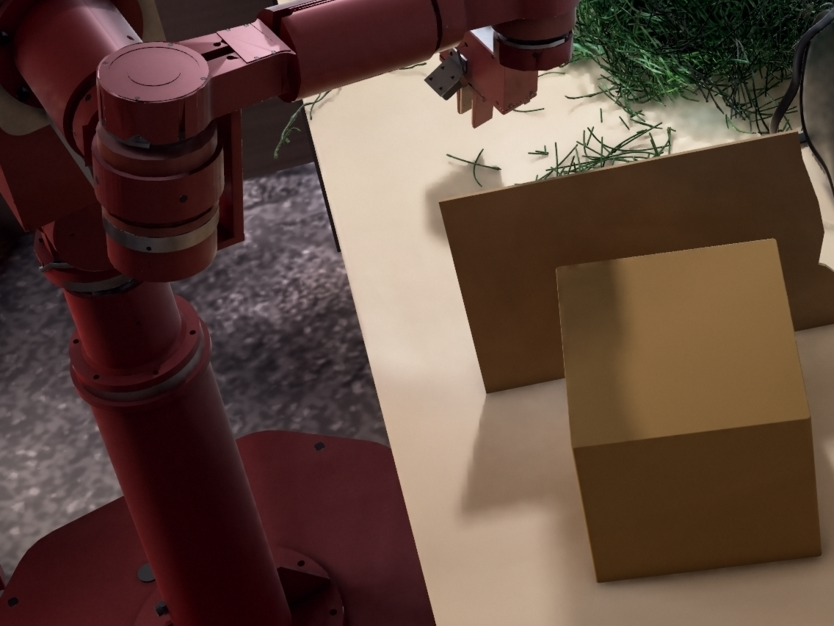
<question>What's the brown cardboard carton's width in m?</question>
<answer>From the image, the width of the brown cardboard carton is estimated at 0.19 m.</answer>
<question>How long is it, the brown cardboard carton in m?</question>
<answer>The longest side of the brown cardboard carton is approximately 0.27 m.</answer>
<question>Depth reading at the brown cardboard carton in m?</question>
<answer>The distance from the camera to the brown cardboard carton is 1.82 m.</answer>
